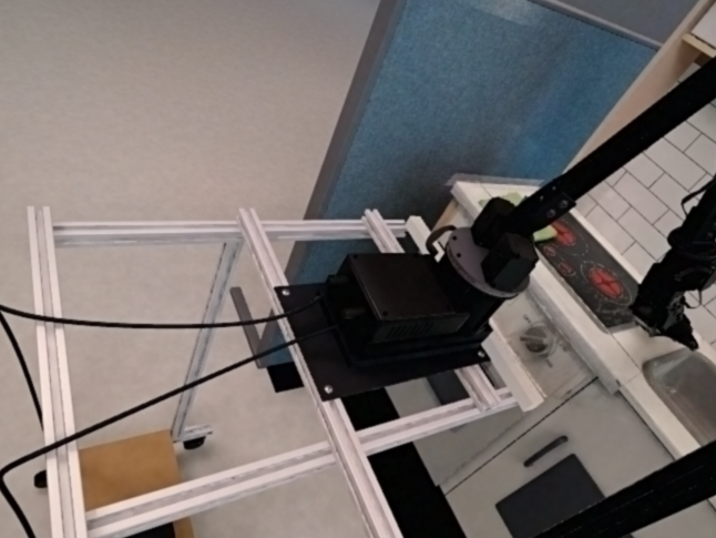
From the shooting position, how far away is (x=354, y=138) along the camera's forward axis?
84.0cm

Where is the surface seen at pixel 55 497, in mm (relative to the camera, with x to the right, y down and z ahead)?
(-200, 151, 318)

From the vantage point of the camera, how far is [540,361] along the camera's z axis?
0.716m

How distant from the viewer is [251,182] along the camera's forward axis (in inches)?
68.75

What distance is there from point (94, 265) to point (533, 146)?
111.7cm

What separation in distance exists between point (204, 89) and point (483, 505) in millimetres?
1921

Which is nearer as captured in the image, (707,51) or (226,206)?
(707,51)

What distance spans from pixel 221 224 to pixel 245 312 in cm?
74.9

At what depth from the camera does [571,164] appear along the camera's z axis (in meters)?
0.865

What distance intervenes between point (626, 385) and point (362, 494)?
39.6 cm

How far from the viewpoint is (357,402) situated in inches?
44.84

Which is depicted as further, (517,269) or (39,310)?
(517,269)

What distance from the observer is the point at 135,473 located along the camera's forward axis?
0.869m

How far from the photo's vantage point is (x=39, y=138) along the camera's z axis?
1.488 meters

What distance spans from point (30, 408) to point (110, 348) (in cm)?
19.6

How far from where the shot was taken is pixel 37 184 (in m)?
1.358

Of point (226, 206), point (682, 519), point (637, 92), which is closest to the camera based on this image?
point (682, 519)

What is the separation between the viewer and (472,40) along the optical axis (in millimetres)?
811

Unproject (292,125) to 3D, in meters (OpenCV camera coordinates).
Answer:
(-0.292, -0.633, 2.146)

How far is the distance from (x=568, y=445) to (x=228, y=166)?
145.7cm

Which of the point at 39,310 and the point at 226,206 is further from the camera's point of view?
the point at 226,206

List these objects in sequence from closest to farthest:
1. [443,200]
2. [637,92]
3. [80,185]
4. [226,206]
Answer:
[637,92] → [443,200] → [80,185] → [226,206]

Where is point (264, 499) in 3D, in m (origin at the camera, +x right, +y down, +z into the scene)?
(-0.196, 0.482, 1.009)
